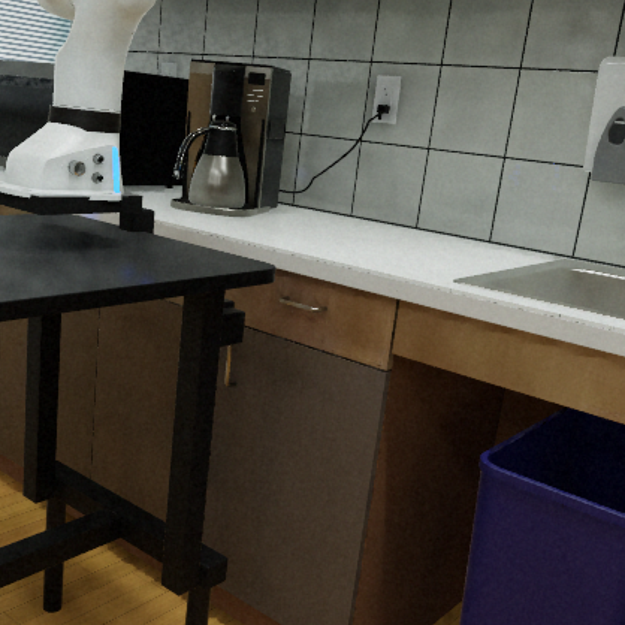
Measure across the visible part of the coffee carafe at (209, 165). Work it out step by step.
True size ≈ 18.9 cm
Edges: (209, 127), (209, 206)
Size in the image = 206 - 127 = 79 px
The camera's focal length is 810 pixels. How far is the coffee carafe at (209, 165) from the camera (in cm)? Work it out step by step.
Distance from the camera = focal length × true size / size in the image = 810 × 18.9 / 79 = 193.8 cm
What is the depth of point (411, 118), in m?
2.032
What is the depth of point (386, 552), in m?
1.649
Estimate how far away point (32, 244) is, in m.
1.326
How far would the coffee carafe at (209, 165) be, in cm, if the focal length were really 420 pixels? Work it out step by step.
Distance from the camera = focal length × true size / size in the image = 420 × 18.9 / 79 = 100.5 cm
